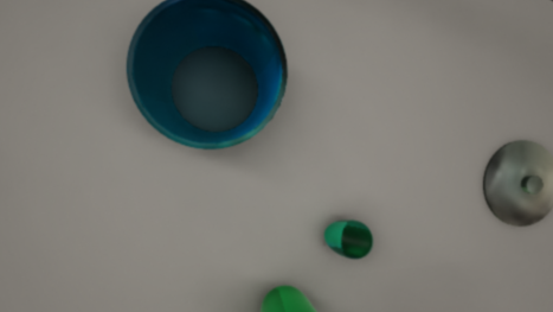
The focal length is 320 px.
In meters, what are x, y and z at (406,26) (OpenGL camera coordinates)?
(0.130, 0.129, -0.314)

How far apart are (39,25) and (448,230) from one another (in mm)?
425

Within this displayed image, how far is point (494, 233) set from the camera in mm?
333

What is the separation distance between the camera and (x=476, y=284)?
332mm

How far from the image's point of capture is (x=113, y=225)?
0.280 metres

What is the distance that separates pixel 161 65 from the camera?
0.261 meters

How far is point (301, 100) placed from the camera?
30.1cm

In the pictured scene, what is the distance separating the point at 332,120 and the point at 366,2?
0.120 m

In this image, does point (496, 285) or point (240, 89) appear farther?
point (496, 285)

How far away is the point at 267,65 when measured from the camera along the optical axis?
26.3 centimetres

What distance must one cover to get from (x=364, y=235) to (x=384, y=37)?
0.192m

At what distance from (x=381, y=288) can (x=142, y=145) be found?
26.8 cm

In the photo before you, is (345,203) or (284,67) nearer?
(284,67)

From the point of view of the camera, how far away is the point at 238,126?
290mm

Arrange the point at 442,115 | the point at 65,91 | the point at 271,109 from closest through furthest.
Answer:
the point at 271,109 < the point at 65,91 < the point at 442,115

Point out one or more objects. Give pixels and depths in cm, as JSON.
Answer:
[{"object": "blue round container", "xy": [180, 74], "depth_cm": 28.3}]

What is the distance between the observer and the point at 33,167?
0.270m

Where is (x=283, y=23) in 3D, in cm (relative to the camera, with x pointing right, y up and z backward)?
(0.7, 12.5, -29.6)
